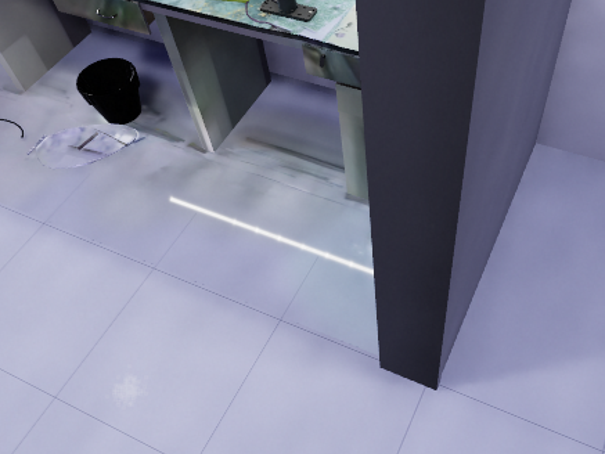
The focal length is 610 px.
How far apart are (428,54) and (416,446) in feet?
4.63

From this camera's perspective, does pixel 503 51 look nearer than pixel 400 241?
Yes

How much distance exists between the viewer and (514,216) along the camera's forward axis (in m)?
2.47

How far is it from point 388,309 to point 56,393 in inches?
50.98

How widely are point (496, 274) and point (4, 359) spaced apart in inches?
74.90

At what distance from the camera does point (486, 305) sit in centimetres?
224.7

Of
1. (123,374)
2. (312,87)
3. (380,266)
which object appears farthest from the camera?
(312,87)

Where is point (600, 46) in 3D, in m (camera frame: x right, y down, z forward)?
(1.113, -0.675, 2.199)

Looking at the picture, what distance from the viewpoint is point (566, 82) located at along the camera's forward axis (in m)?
2.38

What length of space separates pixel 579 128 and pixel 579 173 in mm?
197

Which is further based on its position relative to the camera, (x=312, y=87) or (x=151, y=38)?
(x=151, y=38)

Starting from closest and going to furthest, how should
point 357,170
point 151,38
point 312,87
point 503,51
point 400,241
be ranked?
point 503,51, point 400,241, point 357,170, point 312,87, point 151,38

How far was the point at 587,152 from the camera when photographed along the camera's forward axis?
102.11 inches

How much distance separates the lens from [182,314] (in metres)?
2.40

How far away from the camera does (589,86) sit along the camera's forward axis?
234.7cm

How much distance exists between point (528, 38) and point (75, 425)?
1.92 meters

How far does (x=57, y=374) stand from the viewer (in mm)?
2322

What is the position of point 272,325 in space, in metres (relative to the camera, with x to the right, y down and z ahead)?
(-0.112, 0.377, 2.320)

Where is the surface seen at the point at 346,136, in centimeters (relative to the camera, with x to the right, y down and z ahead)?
(17.6, -35.3, 237.3)

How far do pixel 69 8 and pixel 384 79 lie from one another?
1912 millimetres

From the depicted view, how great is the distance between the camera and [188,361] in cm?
227.8

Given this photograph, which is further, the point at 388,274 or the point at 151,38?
the point at 151,38

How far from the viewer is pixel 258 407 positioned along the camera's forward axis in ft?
7.00
